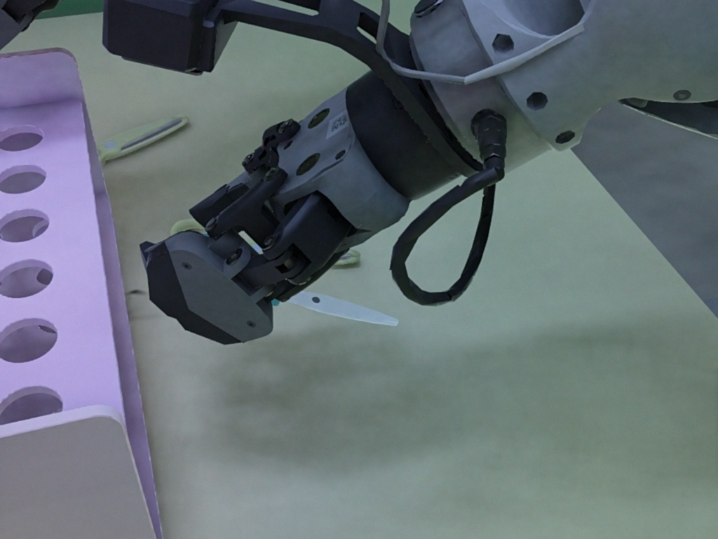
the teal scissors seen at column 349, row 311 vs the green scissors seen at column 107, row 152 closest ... the teal scissors
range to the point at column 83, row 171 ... 43.0 cm
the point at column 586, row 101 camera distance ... 27.8 cm
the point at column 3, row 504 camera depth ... 29.4 cm
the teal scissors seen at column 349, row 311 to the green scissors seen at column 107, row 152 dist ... 30.6 cm
